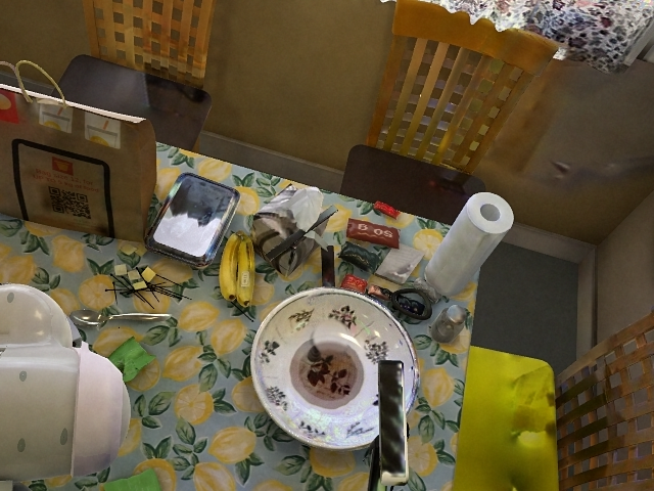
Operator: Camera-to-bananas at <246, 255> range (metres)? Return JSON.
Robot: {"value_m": 1.51}
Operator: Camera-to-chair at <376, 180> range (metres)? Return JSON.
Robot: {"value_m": 2.08}
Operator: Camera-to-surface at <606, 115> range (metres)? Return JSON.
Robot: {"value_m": 2.07}
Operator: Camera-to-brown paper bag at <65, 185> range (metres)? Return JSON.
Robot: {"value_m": 1.39}
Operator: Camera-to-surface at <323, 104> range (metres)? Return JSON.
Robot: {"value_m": 2.29}
